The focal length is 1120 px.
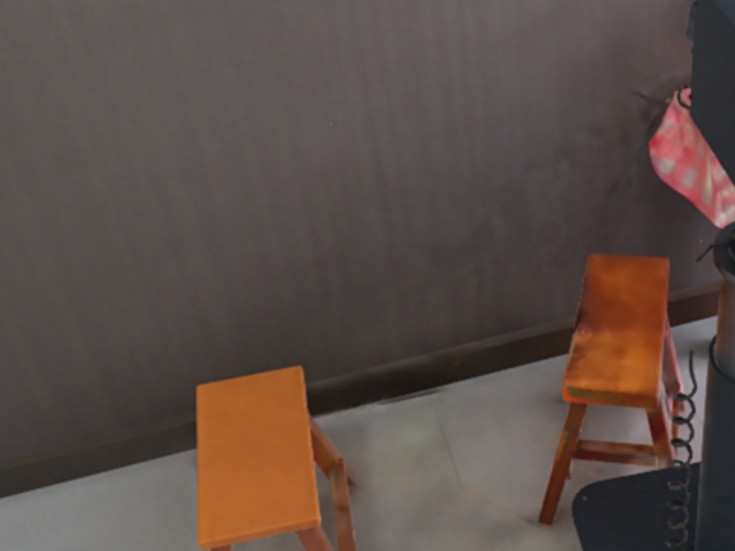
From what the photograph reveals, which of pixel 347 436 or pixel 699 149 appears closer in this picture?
pixel 699 149

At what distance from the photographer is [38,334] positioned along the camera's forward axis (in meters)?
2.537

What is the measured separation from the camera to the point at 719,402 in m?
1.713

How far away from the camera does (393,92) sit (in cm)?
232.9

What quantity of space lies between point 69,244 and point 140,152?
26.8 cm

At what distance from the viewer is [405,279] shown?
2648 millimetres

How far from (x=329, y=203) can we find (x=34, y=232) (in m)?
0.616

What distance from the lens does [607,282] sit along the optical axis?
242.4cm

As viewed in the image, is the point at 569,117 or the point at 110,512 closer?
the point at 569,117

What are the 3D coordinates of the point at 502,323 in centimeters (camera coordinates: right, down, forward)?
(34.1, 12.1, 279.9)

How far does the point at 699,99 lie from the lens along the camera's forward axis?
1.511 m

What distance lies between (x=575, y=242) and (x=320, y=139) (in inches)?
28.10

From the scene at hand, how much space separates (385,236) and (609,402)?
2.150 feet

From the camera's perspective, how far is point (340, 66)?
2268 mm

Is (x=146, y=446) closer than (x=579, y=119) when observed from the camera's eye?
No

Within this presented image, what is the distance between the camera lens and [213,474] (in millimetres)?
2239

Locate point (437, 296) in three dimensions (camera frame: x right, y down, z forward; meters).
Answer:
(0.169, 0.050, 2.700)
